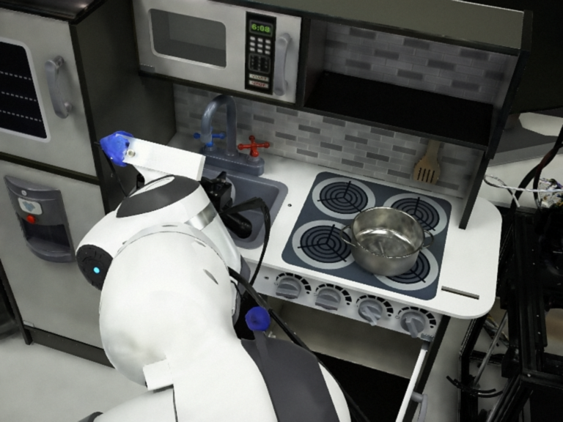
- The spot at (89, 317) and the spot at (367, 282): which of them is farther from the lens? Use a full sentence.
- Comparing the spot at (89, 317) with the spot at (367, 282), the object at greater depth is the spot at (89, 317).
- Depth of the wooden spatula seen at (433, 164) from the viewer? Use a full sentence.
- From the viewpoint of this photo, the wooden spatula seen at (433, 164) is 114.3cm away.
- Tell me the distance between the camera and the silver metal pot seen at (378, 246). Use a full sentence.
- From the lens, the silver metal pot seen at (378, 246) is about 108.4cm away.
